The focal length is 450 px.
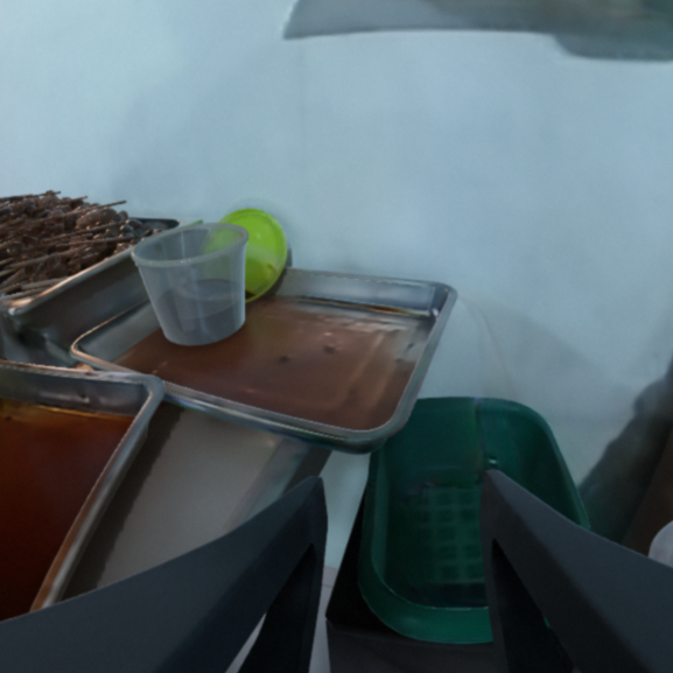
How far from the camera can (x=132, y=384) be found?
0.359 m

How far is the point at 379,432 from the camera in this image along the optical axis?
29.1 centimetres

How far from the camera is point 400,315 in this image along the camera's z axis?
0.516 m

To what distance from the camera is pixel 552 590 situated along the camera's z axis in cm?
4.3

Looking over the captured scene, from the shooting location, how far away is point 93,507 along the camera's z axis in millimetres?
240

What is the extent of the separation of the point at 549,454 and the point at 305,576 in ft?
1.504

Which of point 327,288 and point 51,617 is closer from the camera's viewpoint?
point 51,617

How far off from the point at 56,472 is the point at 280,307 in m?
0.332

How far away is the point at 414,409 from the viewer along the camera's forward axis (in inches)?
21.45

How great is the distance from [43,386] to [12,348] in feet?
0.380

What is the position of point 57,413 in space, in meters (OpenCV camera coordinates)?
(-0.264, 0.078, 0.367)

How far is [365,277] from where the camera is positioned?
21.00 inches

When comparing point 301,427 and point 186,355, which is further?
point 186,355

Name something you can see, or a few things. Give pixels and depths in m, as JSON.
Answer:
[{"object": "sauce tray", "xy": [319, 356], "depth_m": 0.450}, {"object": "clear plastic cup", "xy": [207, 310], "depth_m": 0.461}]

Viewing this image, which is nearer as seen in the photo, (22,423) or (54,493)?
(54,493)

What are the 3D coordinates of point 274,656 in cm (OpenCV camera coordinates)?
(-1.3, 5.7, 6.7)

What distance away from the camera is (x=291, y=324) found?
513 millimetres

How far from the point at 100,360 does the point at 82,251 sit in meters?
0.196
